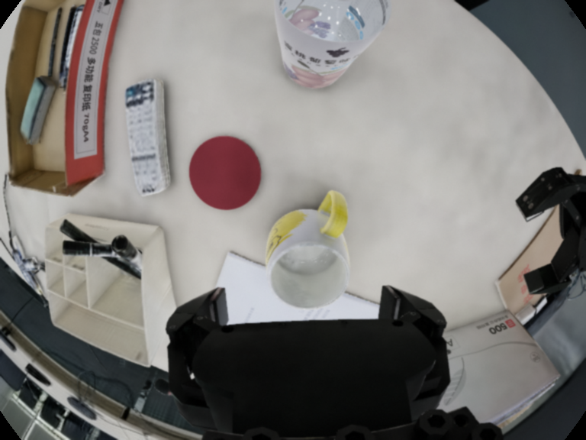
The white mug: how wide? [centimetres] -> 8.2 cm
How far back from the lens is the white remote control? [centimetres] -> 25.5 cm
